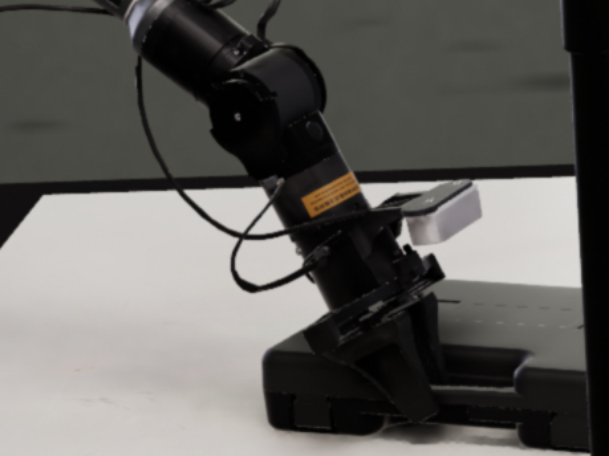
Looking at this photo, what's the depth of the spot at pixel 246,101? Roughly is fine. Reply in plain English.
That's 3.4 m.
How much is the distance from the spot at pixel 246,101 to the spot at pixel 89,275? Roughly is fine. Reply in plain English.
Approximately 0.6 m.
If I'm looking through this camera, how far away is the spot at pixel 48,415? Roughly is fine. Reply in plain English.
It's roughly 3.5 m from the lens.
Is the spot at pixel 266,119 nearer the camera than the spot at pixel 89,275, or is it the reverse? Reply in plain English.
The spot at pixel 266,119 is the nearer one.
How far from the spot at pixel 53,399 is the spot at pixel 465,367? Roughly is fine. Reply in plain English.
About 0.3 m.
